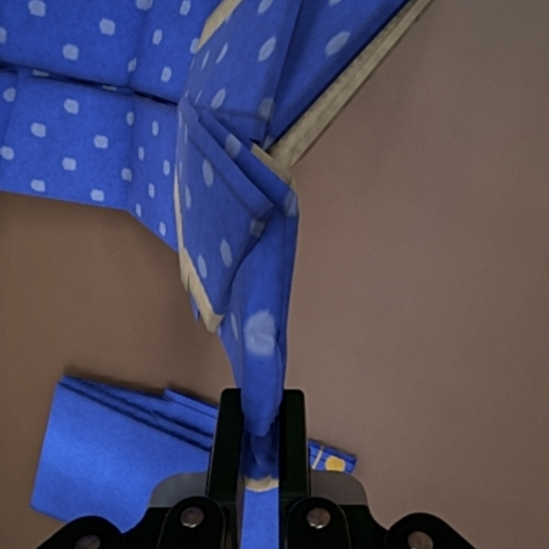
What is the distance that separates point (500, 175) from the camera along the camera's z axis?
0.310m

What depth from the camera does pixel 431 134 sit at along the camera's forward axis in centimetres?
30.9

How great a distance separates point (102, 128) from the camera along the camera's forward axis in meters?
0.297

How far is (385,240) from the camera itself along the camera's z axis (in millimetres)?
333

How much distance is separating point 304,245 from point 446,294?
0.350 ft

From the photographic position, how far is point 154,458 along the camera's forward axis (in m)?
0.393

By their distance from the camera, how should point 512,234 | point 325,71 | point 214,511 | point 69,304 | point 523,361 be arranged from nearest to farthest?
point 214,511
point 325,71
point 512,234
point 523,361
point 69,304

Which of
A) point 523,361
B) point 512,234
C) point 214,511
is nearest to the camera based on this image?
point 214,511

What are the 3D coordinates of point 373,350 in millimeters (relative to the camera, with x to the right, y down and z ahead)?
(74, 57, 358)

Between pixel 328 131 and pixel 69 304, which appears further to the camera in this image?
pixel 69 304

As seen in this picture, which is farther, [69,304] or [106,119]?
[69,304]

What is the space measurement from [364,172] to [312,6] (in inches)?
6.75

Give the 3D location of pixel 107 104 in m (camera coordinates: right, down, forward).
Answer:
(-0.101, -0.103, 0.291)

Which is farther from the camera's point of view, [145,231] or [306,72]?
[145,231]

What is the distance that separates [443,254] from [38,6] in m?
0.287

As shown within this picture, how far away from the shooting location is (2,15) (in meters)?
0.256

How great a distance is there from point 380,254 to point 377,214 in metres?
0.029

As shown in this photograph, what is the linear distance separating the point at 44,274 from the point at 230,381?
0.554 feet

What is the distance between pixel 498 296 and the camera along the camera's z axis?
33.3cm

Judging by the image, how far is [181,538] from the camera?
89mm

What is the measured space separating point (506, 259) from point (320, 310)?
0.133m

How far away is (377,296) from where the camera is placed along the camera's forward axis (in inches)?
13.60

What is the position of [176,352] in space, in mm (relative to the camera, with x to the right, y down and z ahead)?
(-78, 62, 382)
